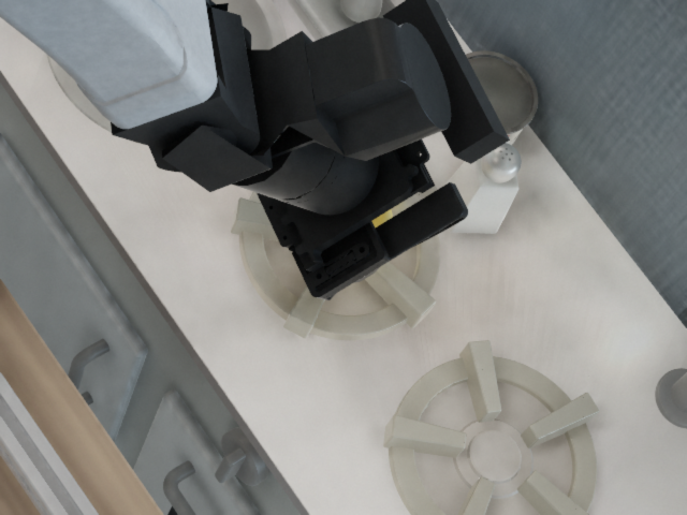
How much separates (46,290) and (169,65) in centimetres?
52.0

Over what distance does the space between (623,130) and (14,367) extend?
1.382 feet

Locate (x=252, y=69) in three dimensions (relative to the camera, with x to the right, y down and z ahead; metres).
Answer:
(-0.045, -0.094, 0.894)

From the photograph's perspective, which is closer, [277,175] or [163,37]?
[163,37]

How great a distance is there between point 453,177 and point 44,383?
331 mm

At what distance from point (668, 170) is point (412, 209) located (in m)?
0.198

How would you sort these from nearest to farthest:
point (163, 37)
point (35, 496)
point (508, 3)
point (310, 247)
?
point (163, 37) → point (35, 496) → point (310, 247) → point (508, 3)

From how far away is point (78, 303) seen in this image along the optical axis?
123.8 centimetres

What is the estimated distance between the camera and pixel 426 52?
2.988 ft

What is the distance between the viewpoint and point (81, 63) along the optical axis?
30.99 inches

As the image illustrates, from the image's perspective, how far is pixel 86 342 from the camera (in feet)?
4.153

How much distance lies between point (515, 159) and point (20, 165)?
351mm

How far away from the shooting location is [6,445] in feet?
2.961

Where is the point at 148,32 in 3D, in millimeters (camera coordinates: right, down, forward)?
(-84, -97, 775)

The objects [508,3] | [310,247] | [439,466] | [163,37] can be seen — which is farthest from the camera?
[508,3]

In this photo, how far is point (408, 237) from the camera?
1003 mm

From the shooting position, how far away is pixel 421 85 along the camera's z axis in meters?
0.885

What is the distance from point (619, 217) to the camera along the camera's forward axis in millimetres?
1179

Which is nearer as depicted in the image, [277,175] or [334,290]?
[277,175]

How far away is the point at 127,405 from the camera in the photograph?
1.279m

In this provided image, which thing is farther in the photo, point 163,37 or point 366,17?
point 366,17

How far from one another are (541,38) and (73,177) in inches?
12.38

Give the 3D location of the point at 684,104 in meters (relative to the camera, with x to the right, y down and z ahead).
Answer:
(0.204, -0.092, 1.072)
